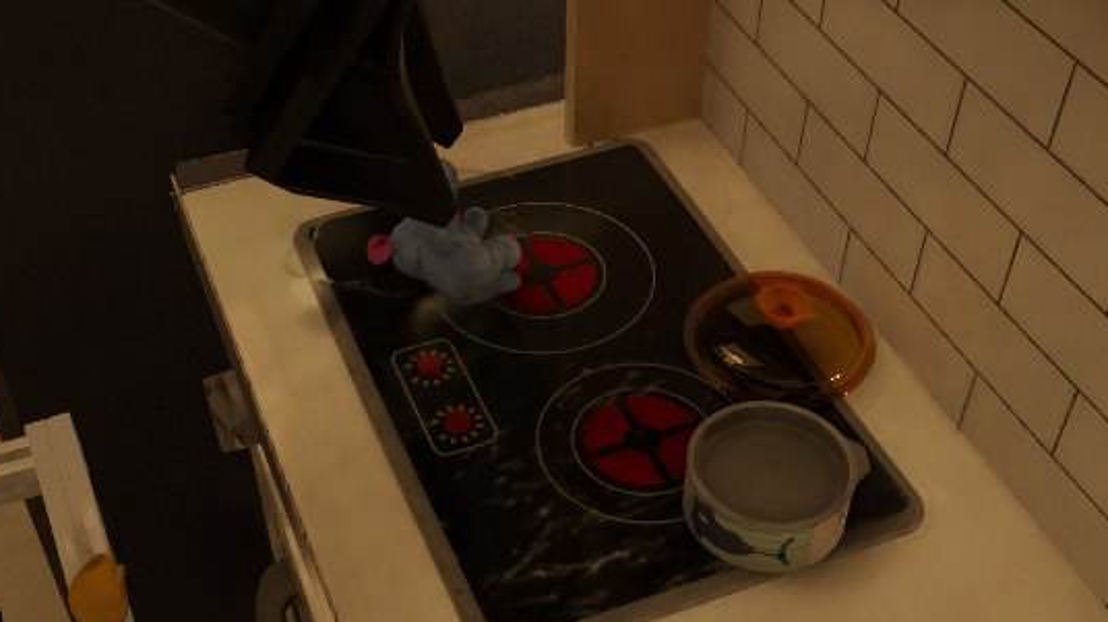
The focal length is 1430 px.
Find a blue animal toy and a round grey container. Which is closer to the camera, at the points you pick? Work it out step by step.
Blue animal toy: at (455, 249), depth ≈ 65.2 cm
Round grey container: at (784, 503), depth ≈ 55.5 cm
Comparison: 55.5 < 65.2
Closer to the camera: round grey container
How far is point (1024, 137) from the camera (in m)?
0.52
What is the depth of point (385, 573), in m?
0.57
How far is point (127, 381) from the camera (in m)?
1.00
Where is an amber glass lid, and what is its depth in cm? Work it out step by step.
Location: (755, 331)
Edges: (682, 326), (876, 348)
Size in the image = √((876 − 682)² + (348 − 326)²) = 195 px
Real size ≈ 8.6 cm
Depth = focal length × real size ÷ size in the image = 1430 × 8.6 ÷ 195 = 63.1 cm
